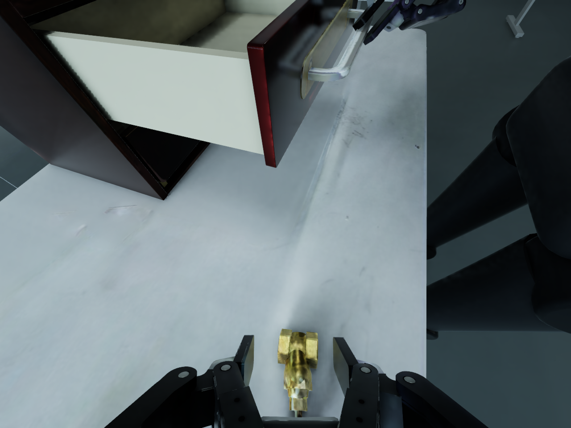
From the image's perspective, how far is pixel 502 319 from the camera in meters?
0.323

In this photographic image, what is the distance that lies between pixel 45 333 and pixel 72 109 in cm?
23.0

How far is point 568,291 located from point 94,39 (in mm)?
480

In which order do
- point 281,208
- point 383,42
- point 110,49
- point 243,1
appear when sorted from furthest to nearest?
point 383,42, point 243,1, point 281,208, point 110,49

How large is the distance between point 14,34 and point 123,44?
8.3 centimetres

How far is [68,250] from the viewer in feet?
0.910

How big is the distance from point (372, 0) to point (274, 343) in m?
0.366

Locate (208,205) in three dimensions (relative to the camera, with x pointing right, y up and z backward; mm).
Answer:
(-110, 12, -306)

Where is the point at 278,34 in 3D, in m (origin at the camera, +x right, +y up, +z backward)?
(-0.004, 0.102, -0.122)

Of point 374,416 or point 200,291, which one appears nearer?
point 374,416

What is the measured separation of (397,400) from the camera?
97mm

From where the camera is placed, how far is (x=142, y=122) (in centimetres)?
20.7

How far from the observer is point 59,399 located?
195 millimetres

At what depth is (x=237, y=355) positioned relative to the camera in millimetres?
123

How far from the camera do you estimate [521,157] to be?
29.9 cm

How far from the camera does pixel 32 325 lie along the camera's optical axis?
0.754 ft

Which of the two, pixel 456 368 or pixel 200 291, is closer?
pixel 200 291
